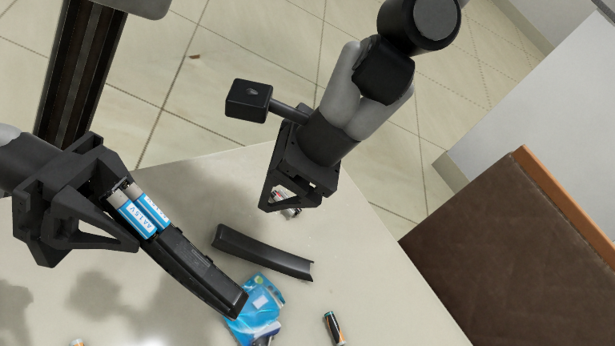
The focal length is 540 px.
Prompt: Nearer to camera: the black battery cover at pixel (x=268, y=259), or the black remote control at pixel (x=178, y=257)? Answer in JSON.
Response: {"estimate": "black remote control"}

Prompt: Nearer to camera: the blue battery at pixel (x=149, y=227), or the spot at pixel (x=283, y=86)? Answer in JSON.
Response: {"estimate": "blue battery at pixel (x=149, y=227)"}

Prompt: Nearer to camera: the spot at pixel (x=352, y=115), or the spot at pixel (x=161, y=175)? Answer in JSON.
Response: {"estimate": "spot at pixel (x=352, y=115)"}

Prompt: Nearer to camera: the spot at pixel (x=81, y=100), or the spot at pixel (x=95, y=264)? Answer in JSON.
Response: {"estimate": "spot at pixel (x=95, y=264)"}

Prompt: How far is the spot at pixel (x=556, y=124) from me, looking through this camera (centimetres)? Answer in JSON.
Response: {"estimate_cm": 225.8}

